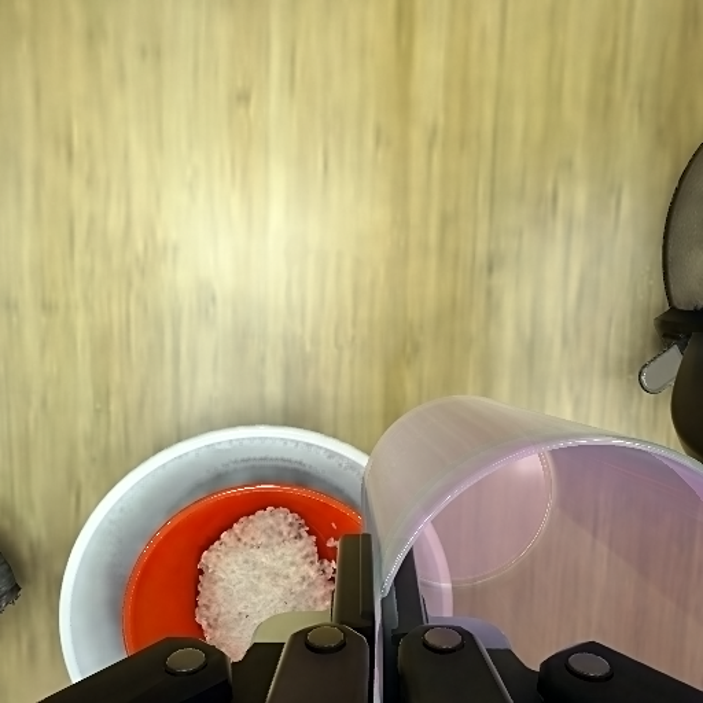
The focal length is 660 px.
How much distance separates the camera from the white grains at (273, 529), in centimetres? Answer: ~29.7 centimetres
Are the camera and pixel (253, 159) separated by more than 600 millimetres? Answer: no
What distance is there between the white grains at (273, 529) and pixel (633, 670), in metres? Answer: ~0.229 metres
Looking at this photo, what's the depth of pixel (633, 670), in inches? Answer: ~3.3 inches
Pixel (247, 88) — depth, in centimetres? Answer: ~28.8 centimetres
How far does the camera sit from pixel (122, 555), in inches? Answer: ~11.0 inches
